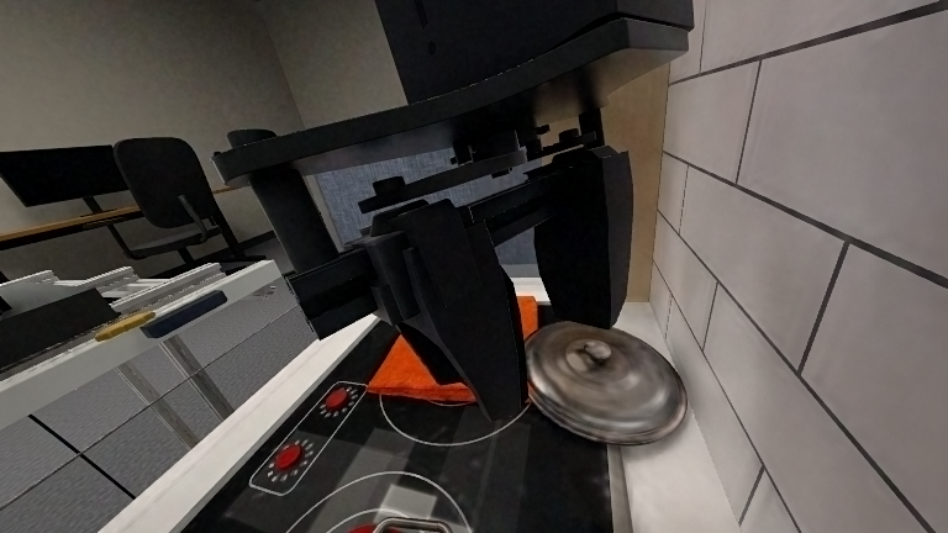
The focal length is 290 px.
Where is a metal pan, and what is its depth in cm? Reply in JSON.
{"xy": [435, 524], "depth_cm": 8.9}
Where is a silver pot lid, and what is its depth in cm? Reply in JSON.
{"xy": [623, 411], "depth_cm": 13.7}
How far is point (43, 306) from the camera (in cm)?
20.0
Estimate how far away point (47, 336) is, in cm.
20.1
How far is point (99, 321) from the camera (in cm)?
22.2
